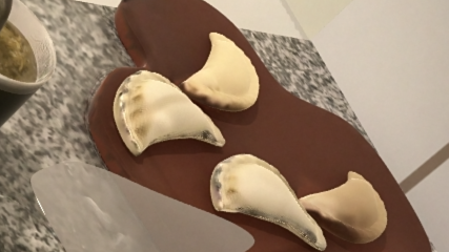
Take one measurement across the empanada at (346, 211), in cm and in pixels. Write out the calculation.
Real size ≈ 4.4 cm
Endpoints: (334, 189), (363, 243)
Size in the image = √((363 − 334)² + (243 − 189)²) = 61 px
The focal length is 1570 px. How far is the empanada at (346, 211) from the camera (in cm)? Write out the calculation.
Depth = focal length × real size / size in the image = 1570 × 4.4 / 61 = 113.2 cm
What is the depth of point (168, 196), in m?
1.015
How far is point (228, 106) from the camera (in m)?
1.115
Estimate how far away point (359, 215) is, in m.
1.114
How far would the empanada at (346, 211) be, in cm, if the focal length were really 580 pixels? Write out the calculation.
Depth = focal length × real size / size in the image = 580 × 4.4 / 61 = 41.8 cm
